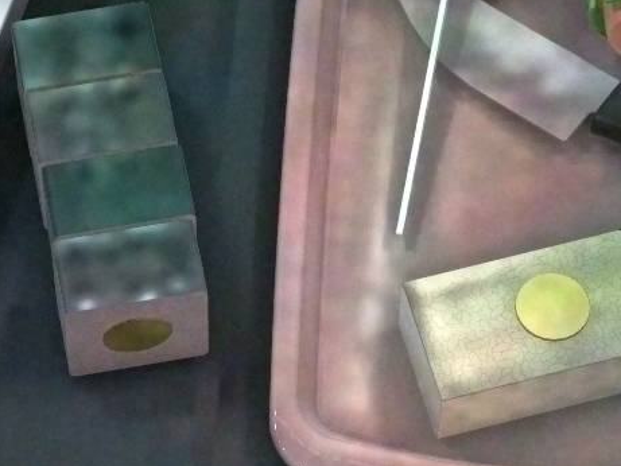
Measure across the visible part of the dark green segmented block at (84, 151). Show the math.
Real size ≈ 3.8 cm
Endpoints: (32, 161), (176, 135)
Apparent size = √((176 - 32)² + (161 - 135)²) = 146 px
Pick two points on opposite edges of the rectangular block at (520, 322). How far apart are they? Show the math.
Real size ≈ 4.1 cm
Endpoints: (505, 258), (542, 412)
Apparent size = √((542 - 505)² + (412 - 258)²) = 158 px
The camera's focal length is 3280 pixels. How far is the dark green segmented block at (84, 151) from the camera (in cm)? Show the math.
Depth = focal length · real size / apparent size = 3280 · 3.8 / 146 = 85.4 cm
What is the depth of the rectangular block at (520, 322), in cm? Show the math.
Depth = focal length · real size / apparent size = 3280 · 4.1 / 158 = 85.1 cm
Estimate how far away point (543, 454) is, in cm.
83.9
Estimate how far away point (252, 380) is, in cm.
85.4
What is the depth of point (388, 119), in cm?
88.4
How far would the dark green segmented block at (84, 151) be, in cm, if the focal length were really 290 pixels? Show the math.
Depth = focal length · real size / apparent size = 290 · 3.8 / 146 = 7.5 cm
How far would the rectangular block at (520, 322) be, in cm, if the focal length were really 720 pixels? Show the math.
Depth = focal length · real size / apparent size = 720 · 4.1 / 158 = 18.7 cm
